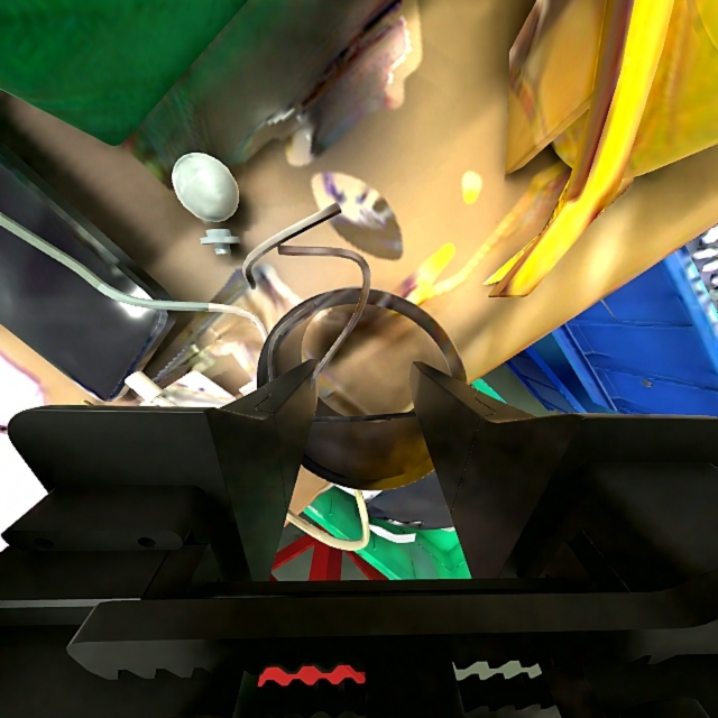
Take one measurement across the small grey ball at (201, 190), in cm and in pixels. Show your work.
True size ≈ 2.5 cm
Edges: (185, 207), (225, 167)
Size in pixels = √((225 − 185)² + (207 − 167)²) = 57 px
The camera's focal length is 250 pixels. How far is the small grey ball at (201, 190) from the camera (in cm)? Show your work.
Distance from the camera = focal length × true size ÷ size in pixels = 250 × 2.5 ÷ 57 = 11.0 cm
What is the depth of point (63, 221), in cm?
10.2
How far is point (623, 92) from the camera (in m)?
0.070
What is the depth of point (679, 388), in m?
0.402
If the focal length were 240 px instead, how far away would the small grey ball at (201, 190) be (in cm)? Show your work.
Distance from the camera = focal length × true size ÷ size in pixels = 240 × 2.5 ÷ 57 = 10.5 cm
